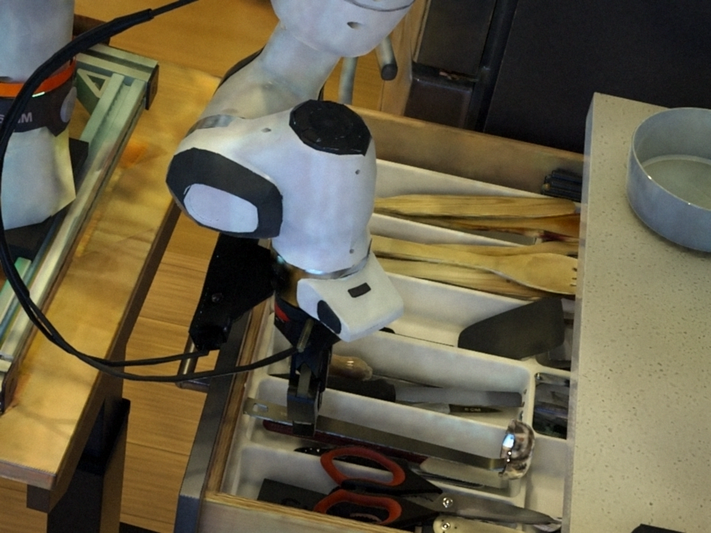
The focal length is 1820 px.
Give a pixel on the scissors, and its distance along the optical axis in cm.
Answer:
[453,502], 170.0 cm

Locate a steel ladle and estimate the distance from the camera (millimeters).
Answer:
(514, 461), 1716 millimeters

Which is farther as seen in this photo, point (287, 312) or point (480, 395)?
point (480, 395)

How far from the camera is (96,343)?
1.654 meters

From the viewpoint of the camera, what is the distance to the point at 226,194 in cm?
153.2

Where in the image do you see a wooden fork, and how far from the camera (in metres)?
(546, 268), 1.960 metres

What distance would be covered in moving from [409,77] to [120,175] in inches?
17.32

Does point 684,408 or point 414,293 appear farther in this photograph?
point 414,293

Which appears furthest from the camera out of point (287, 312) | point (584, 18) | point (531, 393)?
point (584, 18)

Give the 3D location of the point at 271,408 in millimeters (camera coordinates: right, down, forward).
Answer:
(-81, 137, 1759)

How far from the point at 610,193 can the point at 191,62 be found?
1.729 meters

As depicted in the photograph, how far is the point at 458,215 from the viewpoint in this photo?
6.697 feet

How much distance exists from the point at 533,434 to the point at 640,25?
1.689 feet

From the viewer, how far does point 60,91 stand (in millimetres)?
1625

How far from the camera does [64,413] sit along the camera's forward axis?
5.199 ft

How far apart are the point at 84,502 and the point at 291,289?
1.538 ft

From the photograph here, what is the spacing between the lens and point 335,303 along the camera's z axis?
157.0cm

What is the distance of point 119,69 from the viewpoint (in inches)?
75.24

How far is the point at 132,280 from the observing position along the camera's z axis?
1726 mm

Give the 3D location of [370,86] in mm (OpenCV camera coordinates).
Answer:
(29, -351, 3552)

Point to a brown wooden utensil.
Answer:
(569, 232)
